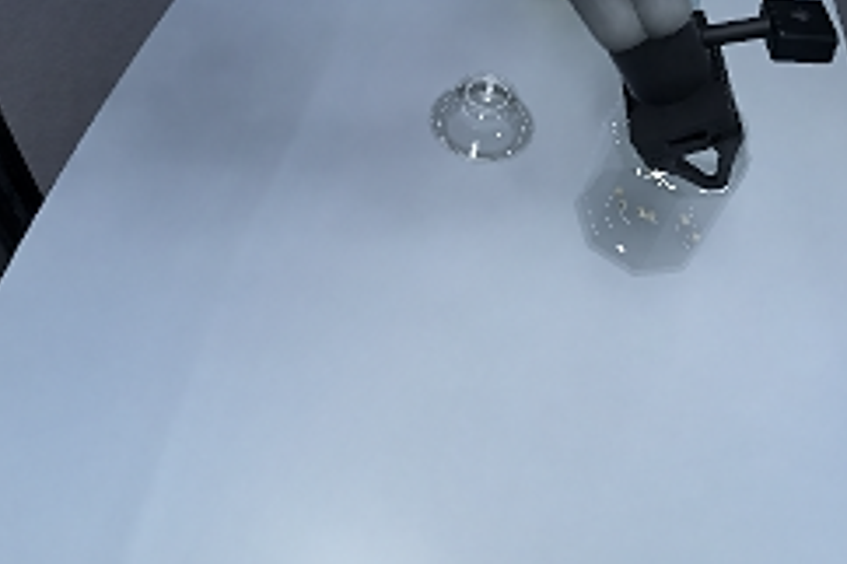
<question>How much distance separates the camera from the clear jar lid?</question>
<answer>659 millimetres</answer>
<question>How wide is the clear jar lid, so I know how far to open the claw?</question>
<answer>82 millimetres</answer>
